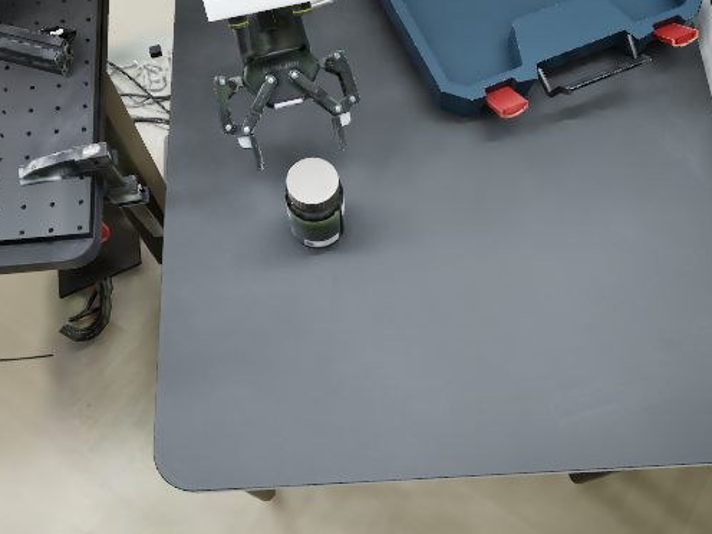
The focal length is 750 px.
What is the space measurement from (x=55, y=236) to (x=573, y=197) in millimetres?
591

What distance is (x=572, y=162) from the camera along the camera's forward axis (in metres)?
0.923

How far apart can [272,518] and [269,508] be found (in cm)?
2.0

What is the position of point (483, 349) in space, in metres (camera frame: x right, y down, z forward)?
(0.142, 0.092, 0.840)

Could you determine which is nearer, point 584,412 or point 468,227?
point 584,412

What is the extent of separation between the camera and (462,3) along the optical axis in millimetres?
996

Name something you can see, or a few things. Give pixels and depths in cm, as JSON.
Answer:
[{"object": "bottle", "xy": [317, 228], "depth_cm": 82.4}]

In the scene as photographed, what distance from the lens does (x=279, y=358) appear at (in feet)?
2.748

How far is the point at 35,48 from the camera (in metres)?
0.843

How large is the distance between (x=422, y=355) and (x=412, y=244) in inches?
5.25

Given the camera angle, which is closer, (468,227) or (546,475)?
(468,227)

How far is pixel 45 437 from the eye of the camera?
153.5 cm

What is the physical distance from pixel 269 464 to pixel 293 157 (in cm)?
36.7

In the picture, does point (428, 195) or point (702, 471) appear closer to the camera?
point (428, 195)

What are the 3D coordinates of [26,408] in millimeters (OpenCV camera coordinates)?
(-674, 289, 1556)

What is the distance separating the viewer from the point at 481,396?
0.821 metres

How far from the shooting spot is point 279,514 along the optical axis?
1478 millimetres

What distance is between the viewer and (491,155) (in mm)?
927
